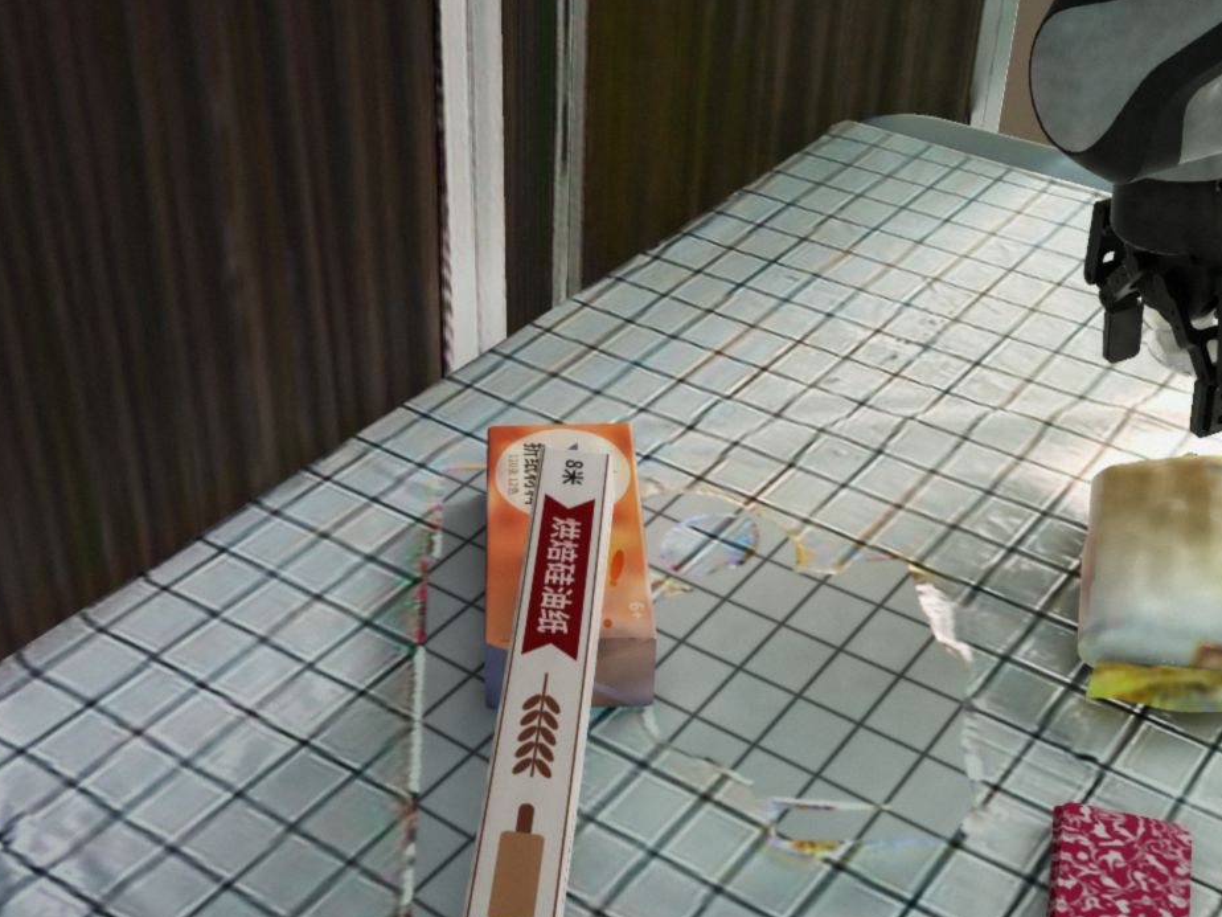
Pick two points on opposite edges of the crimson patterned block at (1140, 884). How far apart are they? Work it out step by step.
Actual size: about 6.1 cm
Opposite edges: (1054, 878), (1190, 889)
Apparent size = sqrt((1190 - 1054)^2 + (889 - 878)^2) = 136 px
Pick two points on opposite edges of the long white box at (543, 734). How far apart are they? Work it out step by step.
Actual size: about 4.5 cm
Opposite edges: (496, 728), (585, 740)
Apparent size = sqrt((585 - 496)^2 + (740 - 728)^2) = 90 px
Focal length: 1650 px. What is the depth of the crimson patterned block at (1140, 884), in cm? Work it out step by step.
Distance from the camera = focal length * actual size / apparent size = 1650 * 6.1 / 136 = 74.0 cm
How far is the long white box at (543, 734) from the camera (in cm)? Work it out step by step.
Distance from the camera = focal length * actual size / apparent size = 1650 * 4.5 / 90 = 82.5 cm
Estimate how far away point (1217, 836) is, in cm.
81.7
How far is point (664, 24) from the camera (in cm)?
171.1
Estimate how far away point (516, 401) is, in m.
1.155
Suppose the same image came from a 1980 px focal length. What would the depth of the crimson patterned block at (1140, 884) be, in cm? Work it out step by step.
Distance from the camera = focal length * actual size / apparent size = 1980 * 6.1 / 136 = 88.8 cm
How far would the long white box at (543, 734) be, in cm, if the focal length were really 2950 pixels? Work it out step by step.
Distance from the camera = focal length * actual size / apparent size = 2950 * 4.5 / 90 = 147.5 cm
